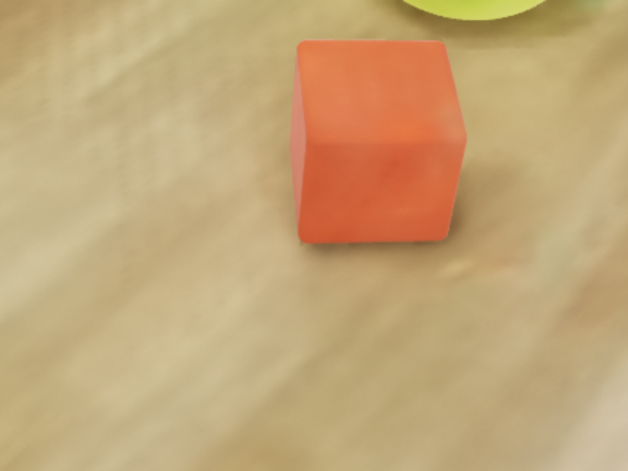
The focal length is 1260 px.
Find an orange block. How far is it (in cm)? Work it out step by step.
Pixel: (368, 156)
Opposite edges: (378, 40), (378, 241)
Size in pixels = 241 - 40 = 201 px
Actual size ≈ 6.8 cm
Distance = focal length · actual size / size in pixels = 1260 · 6.8 / 201 = 42.6 cm
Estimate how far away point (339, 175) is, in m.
0.405
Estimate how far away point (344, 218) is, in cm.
41.9
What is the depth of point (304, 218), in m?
0.418
